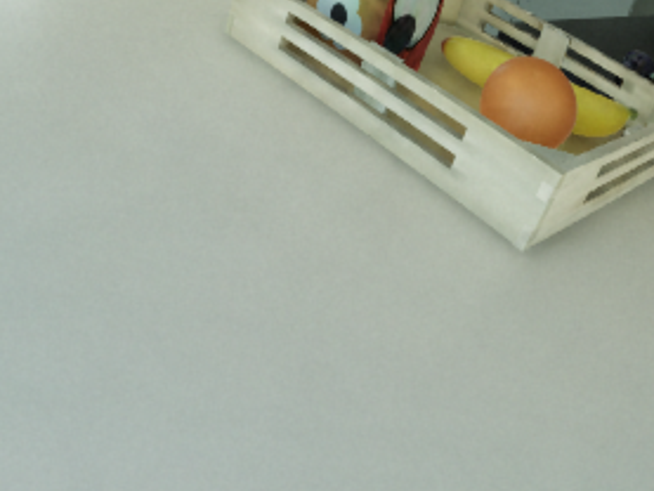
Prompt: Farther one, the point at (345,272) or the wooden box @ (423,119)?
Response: The wooden box @ (423,119)

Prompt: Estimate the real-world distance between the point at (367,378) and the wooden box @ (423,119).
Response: 206 millimetres

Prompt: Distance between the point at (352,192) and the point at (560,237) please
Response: 142 millimetres

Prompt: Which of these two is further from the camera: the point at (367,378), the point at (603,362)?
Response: The point at (603,362)

